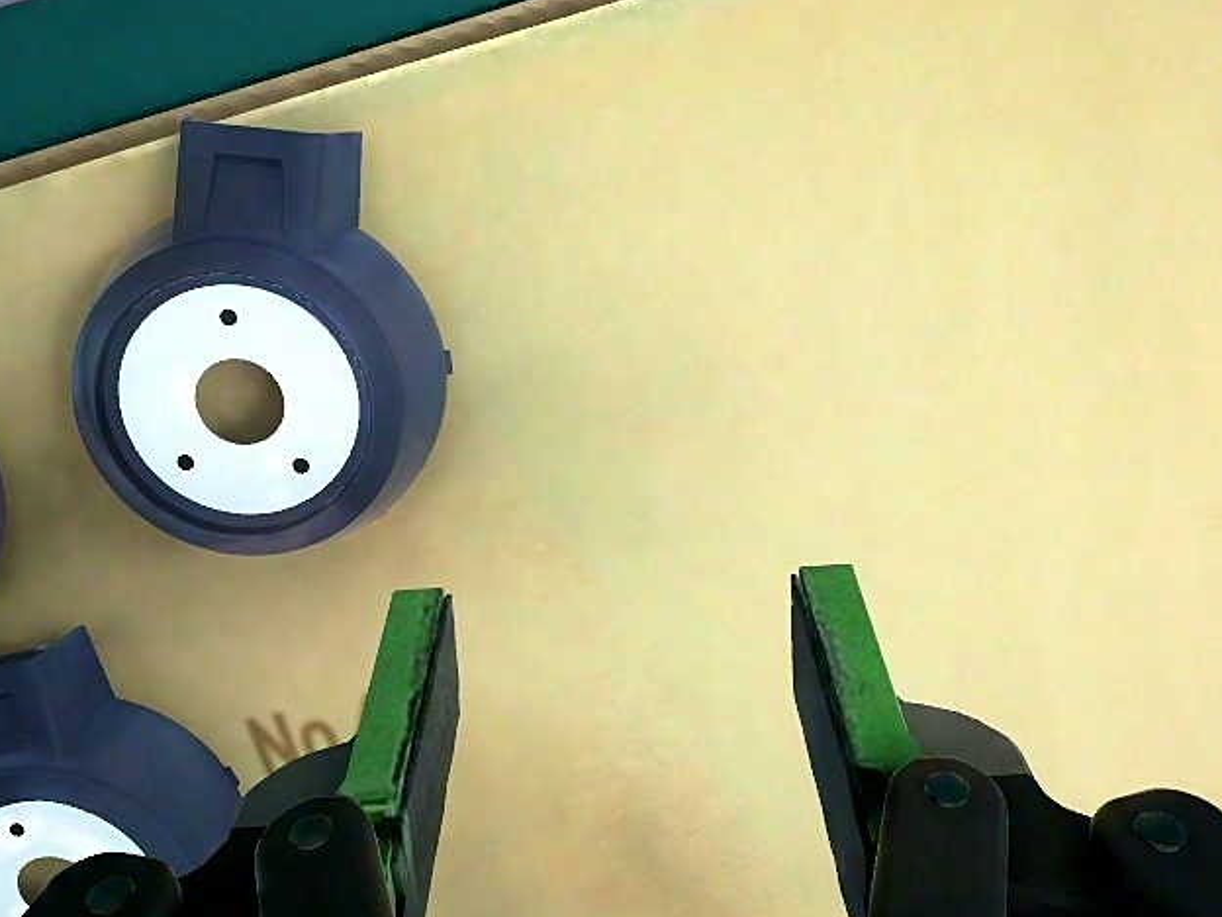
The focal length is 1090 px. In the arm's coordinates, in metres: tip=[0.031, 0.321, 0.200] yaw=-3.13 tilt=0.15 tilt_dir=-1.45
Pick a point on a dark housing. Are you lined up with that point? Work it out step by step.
Dark housing: pixel (375, 371)
Going straight down, the gripper lands at: (621, 373)
Error right in the image ≈ -0.059 m
Error up in the image ≈ 0.013 m
Image right, in the arm's axes = (cos(yaw), sin(yaw)) = (cos(-3.13), sin(-3.13)) = (-1.000, -0.012)
Image up, in the arm's axes = (-sin(yaw), cos(yaw)) = (0.012, -1.000)
Move = error right · image right + error up · image up = -0.059 · (-1.000, -0.012) + 0.013 · (0.012, -1.000) = (0.059, -0.012) m
Target = tip + move = (0.031, 0.321) + (0.059, -0.012) = (0.090, 0.309) m
Distance to move = √(0.059² + (-0.012)²) = 0.060 m
Lined up (within 0.02 m)? 0.060 ≥ 0.02, so no
